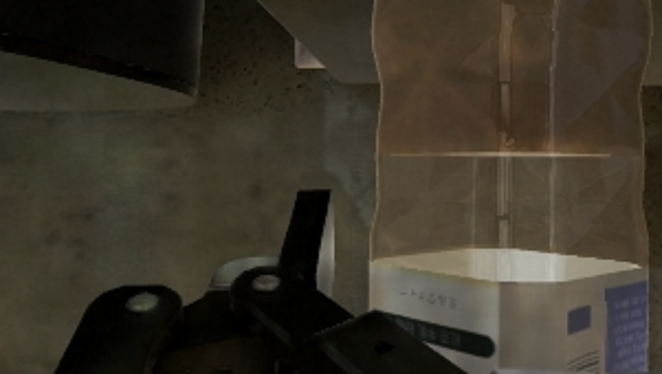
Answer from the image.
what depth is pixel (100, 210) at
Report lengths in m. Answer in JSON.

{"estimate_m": 0.56}

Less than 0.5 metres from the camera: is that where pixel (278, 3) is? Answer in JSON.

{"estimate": true}

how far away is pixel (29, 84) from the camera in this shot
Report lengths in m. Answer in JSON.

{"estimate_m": 0.40}

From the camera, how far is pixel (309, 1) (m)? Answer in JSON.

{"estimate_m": 0.26}

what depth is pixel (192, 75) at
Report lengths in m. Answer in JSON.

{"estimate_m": 0.42}

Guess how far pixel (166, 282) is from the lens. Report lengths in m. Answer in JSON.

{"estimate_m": 0.55}

